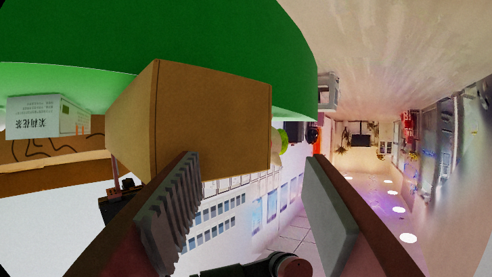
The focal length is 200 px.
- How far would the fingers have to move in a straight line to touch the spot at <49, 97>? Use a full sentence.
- The spot at <49, 97> lies roughly 17.1 centimeters from the fingertips.
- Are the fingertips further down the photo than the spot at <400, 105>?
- Yes.
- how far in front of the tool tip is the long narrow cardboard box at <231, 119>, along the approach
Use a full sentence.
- The long narrow cardboard box at <231, 119> lies ahead of the gripper tips, along the gripper axis, by 3.7 centimeters.
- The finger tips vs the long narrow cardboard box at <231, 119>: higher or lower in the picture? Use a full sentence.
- The finger tips are lower in the picture.
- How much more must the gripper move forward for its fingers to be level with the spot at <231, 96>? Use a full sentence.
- Projected onto the approach axis, the distance from the fingertips to the spot at <231, 96> comes to 4.1 centimeters.
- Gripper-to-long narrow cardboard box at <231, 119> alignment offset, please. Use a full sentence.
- The alignment correction needed for the long narrow cardboard box at <231, 119> in the gripper's frame is 1.2 centimeters left and 1.4 centimeters up.
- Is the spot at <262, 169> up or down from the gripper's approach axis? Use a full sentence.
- For pointing at the spot at <262, 169>, the required vertical shift in the gripper's own frame is down.
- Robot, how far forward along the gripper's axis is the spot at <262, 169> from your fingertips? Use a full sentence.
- Moving straight along its axis, the tool tip reaches the level of the spot at <262, 169> after 4.8 centimeters.
